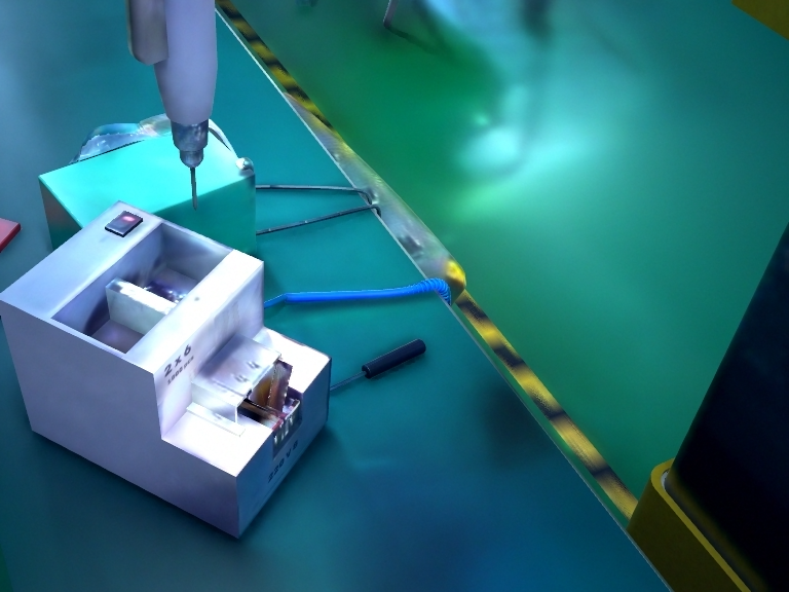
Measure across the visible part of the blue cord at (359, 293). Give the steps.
Real span ≈ 15.8 cm
Opposite edges: (280, 295), (449, 291)
Apparent span = √((449 - 280)² + (295 - 291)²) = 169 px
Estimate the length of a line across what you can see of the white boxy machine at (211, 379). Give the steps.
Real span ≈ 23.5 cm
Opposite edges: (19, 278), (316, 434)
Apparent span = √((316 - 19)² + (434 - 278)²) = 335 px
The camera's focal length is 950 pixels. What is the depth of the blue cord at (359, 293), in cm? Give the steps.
Distance from the camera = focal length · real span / apparent span = 950 · 15.8 / 169 = 88.8 cm
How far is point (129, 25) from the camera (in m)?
0.505
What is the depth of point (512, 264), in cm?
210.8
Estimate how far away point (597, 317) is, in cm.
200.9
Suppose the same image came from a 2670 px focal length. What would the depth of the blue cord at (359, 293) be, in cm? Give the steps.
Distance from the camera = focal length · real span / apparent span = 2670 · 15.8 / 169 = 249.6 cm
